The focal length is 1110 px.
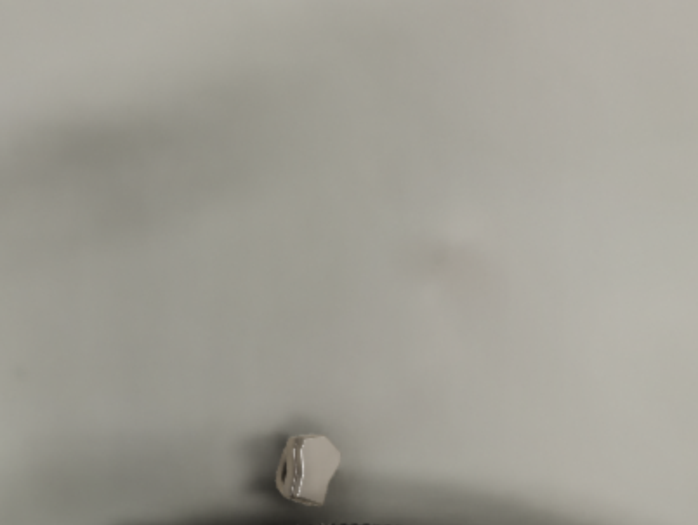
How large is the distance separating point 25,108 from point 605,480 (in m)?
0.13

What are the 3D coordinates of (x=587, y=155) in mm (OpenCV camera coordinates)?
(45, -20, 213)

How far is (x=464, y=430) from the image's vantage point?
19.2 cm

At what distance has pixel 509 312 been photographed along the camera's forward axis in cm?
20.1

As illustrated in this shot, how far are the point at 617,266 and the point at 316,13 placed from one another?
7.7cm

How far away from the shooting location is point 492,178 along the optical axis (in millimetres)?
210

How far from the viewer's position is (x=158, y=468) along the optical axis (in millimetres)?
187

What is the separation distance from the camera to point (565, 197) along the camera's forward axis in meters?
0.21

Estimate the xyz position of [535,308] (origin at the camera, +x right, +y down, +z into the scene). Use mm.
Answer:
(33, 8, 201)

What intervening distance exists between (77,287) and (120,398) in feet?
0.07

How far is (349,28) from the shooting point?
8.69 inches

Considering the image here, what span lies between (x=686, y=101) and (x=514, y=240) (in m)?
0.05

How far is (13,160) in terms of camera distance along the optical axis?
0.678 feet

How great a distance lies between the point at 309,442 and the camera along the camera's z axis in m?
0.18

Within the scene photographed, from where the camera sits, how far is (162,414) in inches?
7.50

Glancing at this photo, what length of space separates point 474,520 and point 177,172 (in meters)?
0.08

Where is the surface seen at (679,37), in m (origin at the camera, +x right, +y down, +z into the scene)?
(0.066, -0.045, 0.224)

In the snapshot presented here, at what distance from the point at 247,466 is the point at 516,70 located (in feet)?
0.30
